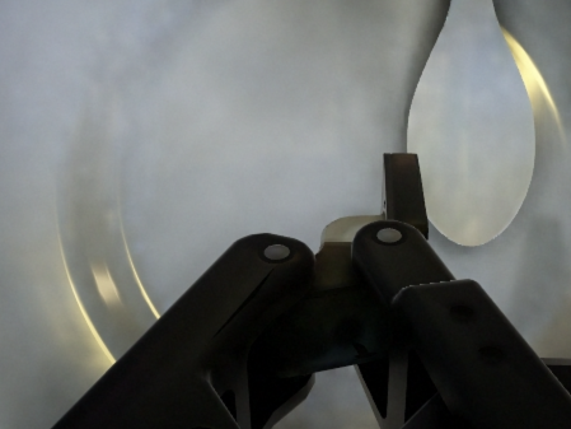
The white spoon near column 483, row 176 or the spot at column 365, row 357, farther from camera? white spoon near column 483, row 176
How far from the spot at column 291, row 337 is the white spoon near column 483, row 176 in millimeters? 95
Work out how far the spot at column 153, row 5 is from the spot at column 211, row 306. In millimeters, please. 119
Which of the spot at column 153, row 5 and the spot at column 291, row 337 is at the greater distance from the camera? spot at column 153, row 5
